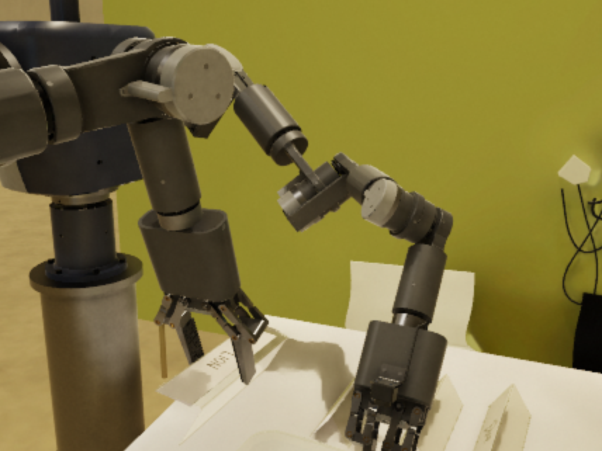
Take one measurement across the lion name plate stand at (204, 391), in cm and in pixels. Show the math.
Physical size ≈ 6.1 cm
Opposite edges: (186, 366), (218, 411)
Apparent size = √((218 − 186)² + (411 − 366)²) = 55 px
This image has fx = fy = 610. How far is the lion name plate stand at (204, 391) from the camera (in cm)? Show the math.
Distance = focal length × physical size ÷ apparent size = 610 × 6.1 ÷ 55 = 67.7 cm
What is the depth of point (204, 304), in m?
0.604
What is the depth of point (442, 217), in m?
0.751
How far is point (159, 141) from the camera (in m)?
0.514
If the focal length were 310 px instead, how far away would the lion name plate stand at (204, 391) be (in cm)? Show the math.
Distance = focal length × physical size ÷ apparent size = 310 × 6.1 ÷ 55 = 34.4 cm
